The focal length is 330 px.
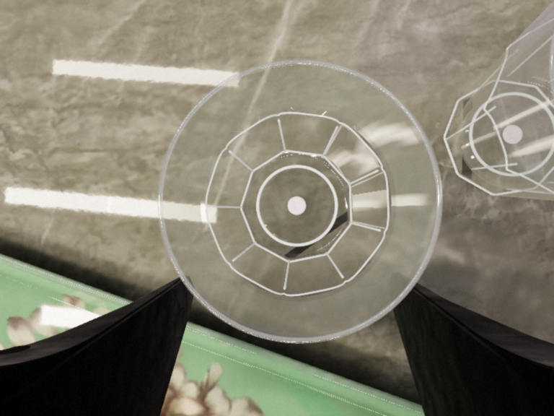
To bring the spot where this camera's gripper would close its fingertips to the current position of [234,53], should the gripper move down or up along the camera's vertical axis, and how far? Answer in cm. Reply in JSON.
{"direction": "up", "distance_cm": 11.5}

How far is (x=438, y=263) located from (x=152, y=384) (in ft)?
0.495

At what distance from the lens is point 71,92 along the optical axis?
196 millimetres

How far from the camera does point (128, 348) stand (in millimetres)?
97

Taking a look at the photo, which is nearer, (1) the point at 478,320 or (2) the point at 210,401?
(1) the point at 478,320

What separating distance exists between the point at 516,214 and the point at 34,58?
0.291 m

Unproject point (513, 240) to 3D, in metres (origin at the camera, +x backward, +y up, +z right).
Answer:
(-0.178, -0.017, 0.128)

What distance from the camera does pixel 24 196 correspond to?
19.7 cm

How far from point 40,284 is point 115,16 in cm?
16.1

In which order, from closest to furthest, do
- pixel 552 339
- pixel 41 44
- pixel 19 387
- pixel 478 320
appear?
pixel 19 387 → pixel 478 320 → pixel 552 339 → pixel 41 44

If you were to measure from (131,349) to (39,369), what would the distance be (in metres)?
0.034

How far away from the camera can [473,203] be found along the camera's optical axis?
0.180 m

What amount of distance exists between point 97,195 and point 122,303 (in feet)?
0.218

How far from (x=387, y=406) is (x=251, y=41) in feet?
0.688

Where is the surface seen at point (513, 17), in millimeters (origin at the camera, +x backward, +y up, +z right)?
(-180, 104, 129)

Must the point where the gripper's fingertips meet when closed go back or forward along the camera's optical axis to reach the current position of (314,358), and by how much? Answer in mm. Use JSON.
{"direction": "forward", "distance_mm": 45}

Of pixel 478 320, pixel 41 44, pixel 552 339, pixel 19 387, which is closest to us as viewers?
pixel 19 387

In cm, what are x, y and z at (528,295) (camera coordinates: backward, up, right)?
(-17.7, -4.7, 13.5)

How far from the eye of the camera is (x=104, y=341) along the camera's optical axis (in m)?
0.086

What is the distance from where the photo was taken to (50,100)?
19.6 centimetres

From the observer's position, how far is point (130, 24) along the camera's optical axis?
0.194 metres

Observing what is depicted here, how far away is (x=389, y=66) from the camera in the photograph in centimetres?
18.4

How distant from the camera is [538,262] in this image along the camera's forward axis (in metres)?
0.177

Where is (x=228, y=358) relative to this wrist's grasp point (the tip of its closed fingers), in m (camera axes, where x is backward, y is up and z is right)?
(-0.044, -0.057, -0.031)

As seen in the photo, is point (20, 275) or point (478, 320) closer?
point (478, 320)

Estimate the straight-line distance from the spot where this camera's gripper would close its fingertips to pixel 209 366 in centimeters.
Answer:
8.7
